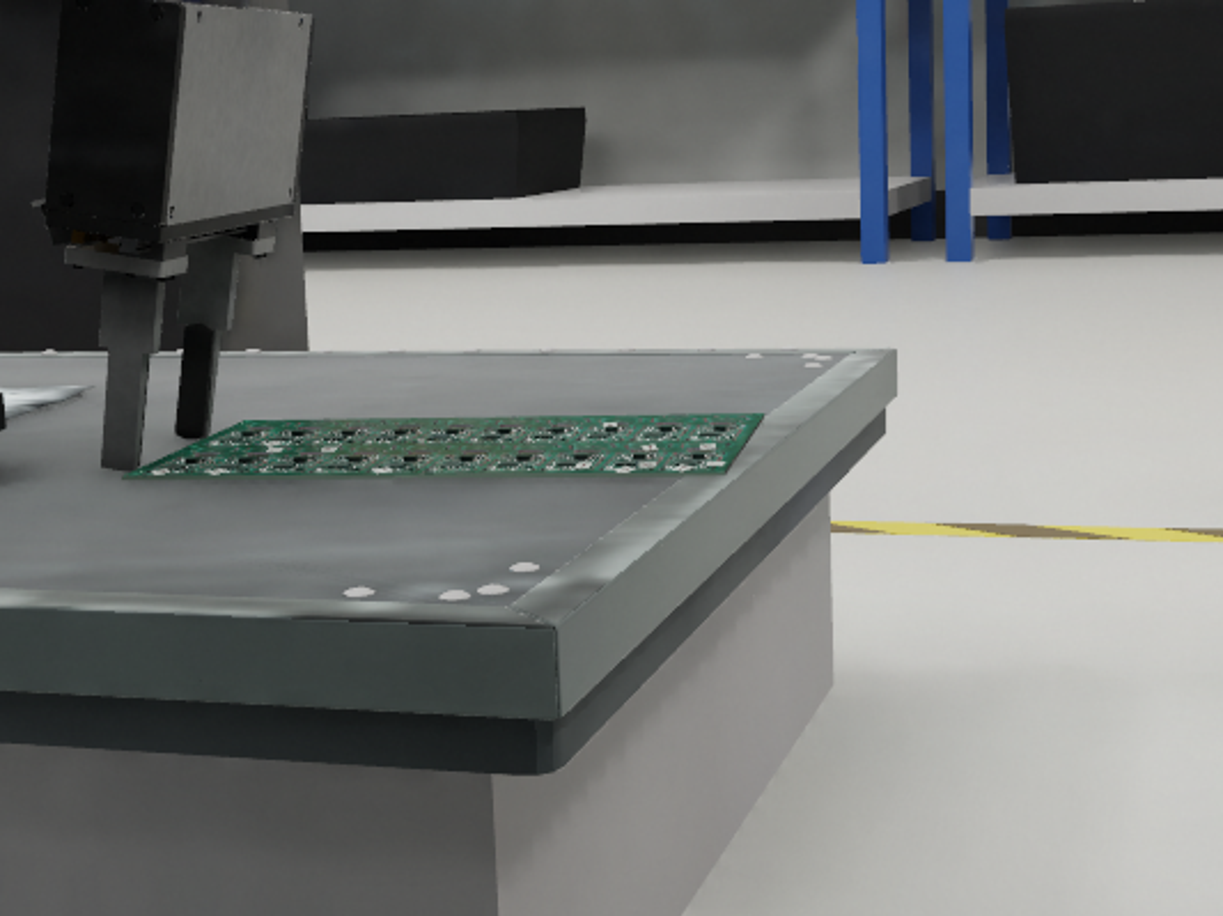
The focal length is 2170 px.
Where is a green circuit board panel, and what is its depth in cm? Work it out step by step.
Pixel: (462, 446)
Opposite edges: (181, 449), (745, 444)
Apparent size = √((745 - 181)² + (449 - 444)²) = 564 px
Actual size ≈ 22.0 cm
Depth = focal length × actual size / apparent size = 2170 × 22.0 / 564 = 84.6 cm
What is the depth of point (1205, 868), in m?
0.812
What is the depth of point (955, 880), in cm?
81.2
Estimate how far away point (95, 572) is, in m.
0.634
